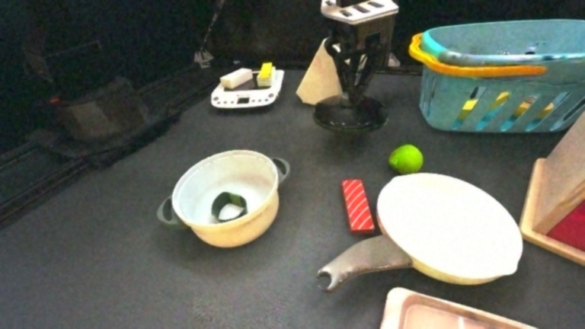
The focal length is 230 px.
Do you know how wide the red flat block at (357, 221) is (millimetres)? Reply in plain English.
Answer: Around 27 mm, I'd say.
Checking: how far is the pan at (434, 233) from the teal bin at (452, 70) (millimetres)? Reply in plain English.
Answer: Around 200 mm.
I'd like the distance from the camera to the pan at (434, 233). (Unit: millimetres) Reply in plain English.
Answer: 241 mm, roughly.
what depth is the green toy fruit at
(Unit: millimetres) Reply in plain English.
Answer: 290 mm from the camera.
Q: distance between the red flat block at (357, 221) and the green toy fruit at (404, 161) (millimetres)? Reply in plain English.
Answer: The distance is about 104 mm.
